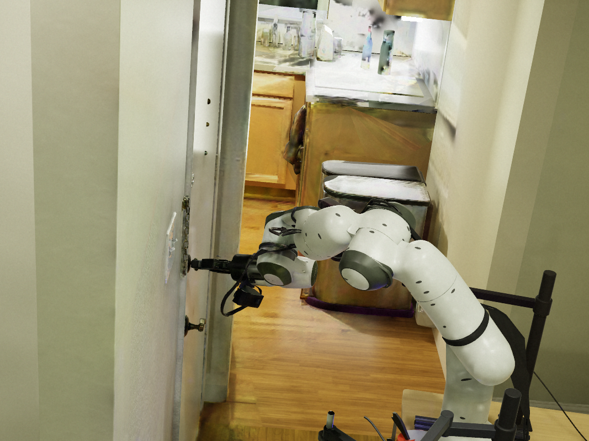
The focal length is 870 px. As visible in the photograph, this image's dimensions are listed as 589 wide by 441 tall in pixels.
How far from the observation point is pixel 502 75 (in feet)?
11.610

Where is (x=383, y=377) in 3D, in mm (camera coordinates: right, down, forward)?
(414, 729, 4009)

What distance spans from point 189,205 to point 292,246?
0.922 ft

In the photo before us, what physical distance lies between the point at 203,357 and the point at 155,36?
2.215 metres

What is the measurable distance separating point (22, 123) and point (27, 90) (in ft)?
0.225

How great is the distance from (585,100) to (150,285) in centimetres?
208.5

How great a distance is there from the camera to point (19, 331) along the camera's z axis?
6.128ft

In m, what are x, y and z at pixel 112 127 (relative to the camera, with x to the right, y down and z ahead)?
(-0.255, -0.131, 1.220)

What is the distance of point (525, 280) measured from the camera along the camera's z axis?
3.474 m

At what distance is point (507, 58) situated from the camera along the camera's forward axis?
3.492 m

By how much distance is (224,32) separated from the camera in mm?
2998

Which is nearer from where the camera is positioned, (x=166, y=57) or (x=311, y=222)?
(x=166, y=57)

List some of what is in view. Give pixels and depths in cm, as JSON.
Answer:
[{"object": "switch plate", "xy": [169, 264], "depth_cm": 197.2}]

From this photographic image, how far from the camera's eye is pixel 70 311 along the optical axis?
1337 millimetres

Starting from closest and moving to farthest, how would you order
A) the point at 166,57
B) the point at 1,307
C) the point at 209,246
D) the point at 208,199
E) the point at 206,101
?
the point at 166,57 < the point at 1,307 < the point at 206,101 < the point at 208,199 < the point at 209,246

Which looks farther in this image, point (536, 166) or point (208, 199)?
point (536, 166)

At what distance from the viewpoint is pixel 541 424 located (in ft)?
7.807

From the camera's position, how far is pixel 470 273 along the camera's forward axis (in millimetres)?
3791
